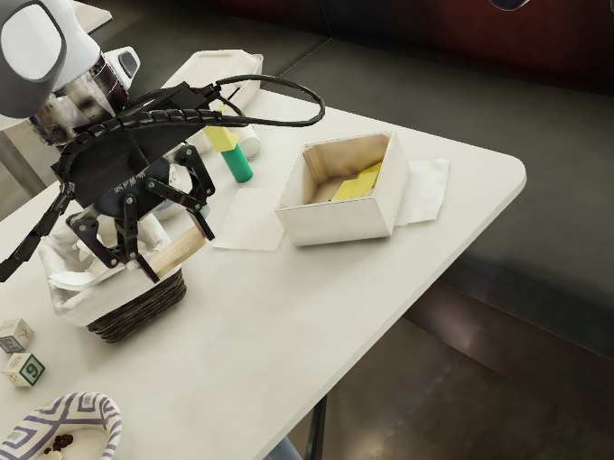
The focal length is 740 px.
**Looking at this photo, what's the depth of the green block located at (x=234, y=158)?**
1.064 m

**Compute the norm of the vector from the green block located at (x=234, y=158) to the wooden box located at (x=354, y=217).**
0.265 m

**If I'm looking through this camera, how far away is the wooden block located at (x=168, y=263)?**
0.768 m

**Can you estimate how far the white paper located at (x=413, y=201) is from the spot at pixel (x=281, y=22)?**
1.368 m

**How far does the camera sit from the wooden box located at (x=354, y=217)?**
0.871 m

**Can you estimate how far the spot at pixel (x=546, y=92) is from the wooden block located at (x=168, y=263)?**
0.973 m

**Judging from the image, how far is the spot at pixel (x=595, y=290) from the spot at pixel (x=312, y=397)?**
0.512 m

